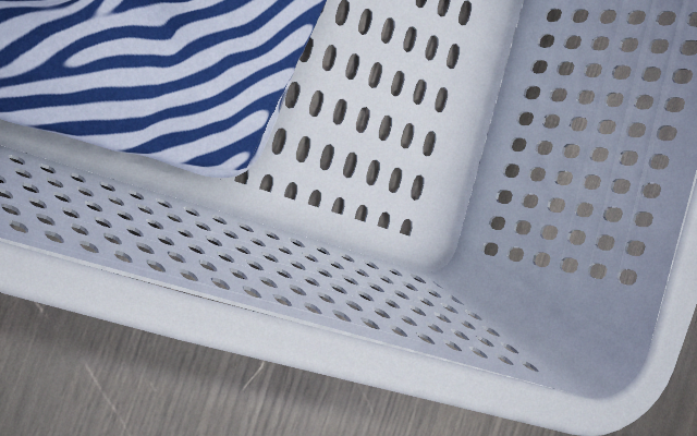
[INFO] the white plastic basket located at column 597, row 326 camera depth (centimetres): 47.2
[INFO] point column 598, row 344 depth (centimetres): 46.8
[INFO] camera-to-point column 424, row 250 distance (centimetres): 52.8
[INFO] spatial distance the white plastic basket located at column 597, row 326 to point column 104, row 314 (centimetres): 18.5
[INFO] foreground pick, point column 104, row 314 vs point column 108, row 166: point column 104, row 314
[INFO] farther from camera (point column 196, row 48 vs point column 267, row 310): point column 196, row 48
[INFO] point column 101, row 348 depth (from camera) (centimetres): 47.6
